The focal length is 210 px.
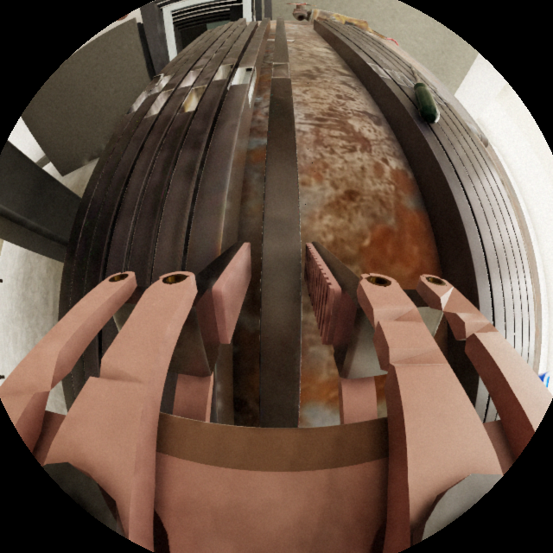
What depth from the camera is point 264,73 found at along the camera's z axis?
19.4 cm

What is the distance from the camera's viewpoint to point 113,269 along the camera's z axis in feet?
0.324

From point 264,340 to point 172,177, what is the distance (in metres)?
0.112

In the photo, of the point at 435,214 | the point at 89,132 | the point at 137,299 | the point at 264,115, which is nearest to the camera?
the point at 137,299

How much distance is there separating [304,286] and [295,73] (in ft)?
0.989

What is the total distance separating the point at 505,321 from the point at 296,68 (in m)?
0.390

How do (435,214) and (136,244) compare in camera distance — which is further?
(435,214)

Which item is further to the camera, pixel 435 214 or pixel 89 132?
pixel 89 132

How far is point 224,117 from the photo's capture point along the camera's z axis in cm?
12.1

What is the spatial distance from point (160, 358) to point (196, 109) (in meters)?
0.192

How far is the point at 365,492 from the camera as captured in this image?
0.010 meters

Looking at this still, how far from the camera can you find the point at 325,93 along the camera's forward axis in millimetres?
180

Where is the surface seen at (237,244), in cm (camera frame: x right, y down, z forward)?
(-1.9, -1.6, 9.8)

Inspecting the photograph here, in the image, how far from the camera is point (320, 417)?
0.379 ft

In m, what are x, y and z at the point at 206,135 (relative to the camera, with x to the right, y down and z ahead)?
(-0.050, -0.100, 0.118)

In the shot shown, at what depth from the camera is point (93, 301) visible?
0.105 ft

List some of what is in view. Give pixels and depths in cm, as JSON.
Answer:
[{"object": "long dark grey metal bar", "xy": [287, 301], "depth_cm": 9.1}]

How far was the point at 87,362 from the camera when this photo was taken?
3.43 inches
